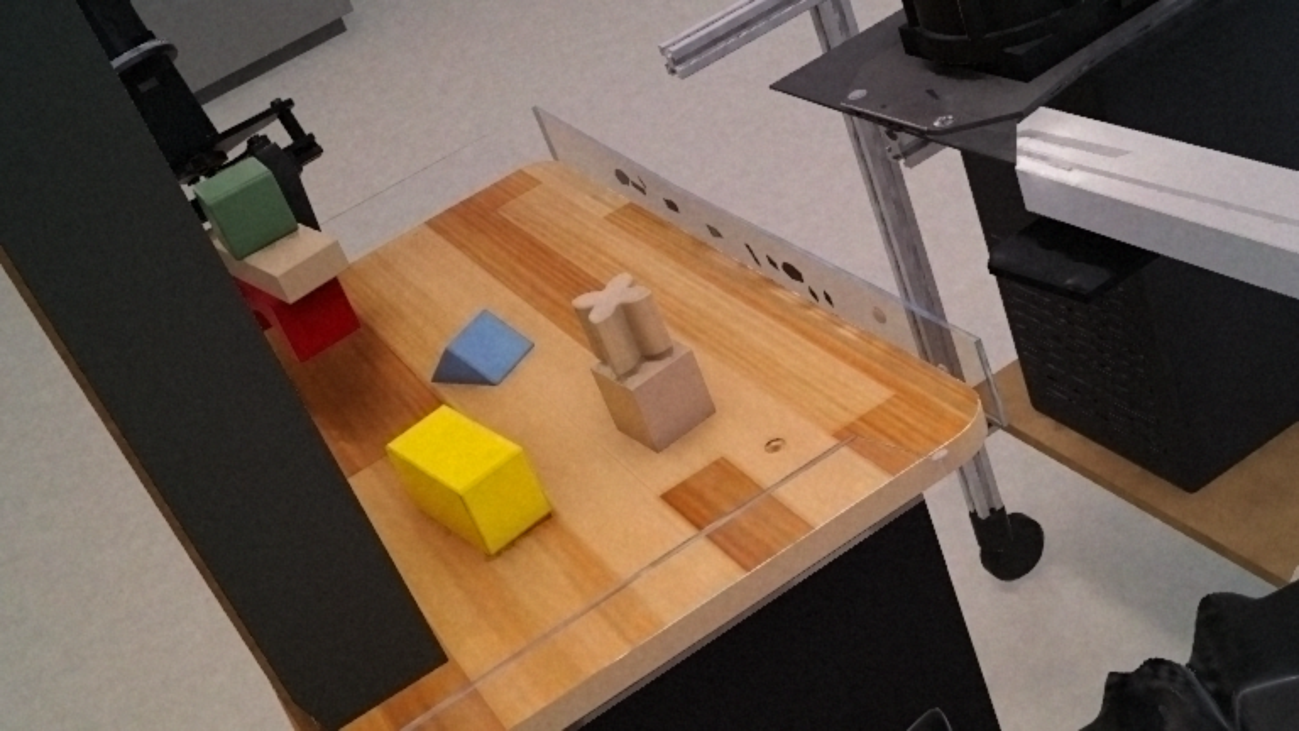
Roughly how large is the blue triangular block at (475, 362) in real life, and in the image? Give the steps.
Real size ≈ 3.4 cm
Edge pixels: (456, 384), (508, 326)
Apparent size = √((508 − 456)² + (384 − 326)²) = 78 px
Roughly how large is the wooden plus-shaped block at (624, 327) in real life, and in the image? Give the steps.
Real size ≈ 2.8 cm
Edge pixels: (604, 289), (640, 356)
Apparent size = √((640 − 604)² + (356 − 289)²) = 76 px
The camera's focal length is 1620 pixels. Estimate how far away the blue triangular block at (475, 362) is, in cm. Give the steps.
Distance = focal length × real size / apparent size = 1620 × 3.4 / 78 = 70.6 cm
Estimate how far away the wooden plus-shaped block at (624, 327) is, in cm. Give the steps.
Distance = focal length × real size / apparent size = 1620 × 2.8 / 76 = 59.7 cm
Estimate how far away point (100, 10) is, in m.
0.673
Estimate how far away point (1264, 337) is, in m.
1.002
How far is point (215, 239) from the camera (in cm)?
68.8
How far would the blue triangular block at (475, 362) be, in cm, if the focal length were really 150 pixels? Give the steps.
Distance = focal length × real size / apparent size = 150 × 3.4 / 78 = 6.5 cm
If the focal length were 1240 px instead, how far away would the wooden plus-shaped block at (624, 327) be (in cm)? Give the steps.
Distance = focal length × real size / apparent size = 1240 × 2.8 / 76 = 45.7 cm
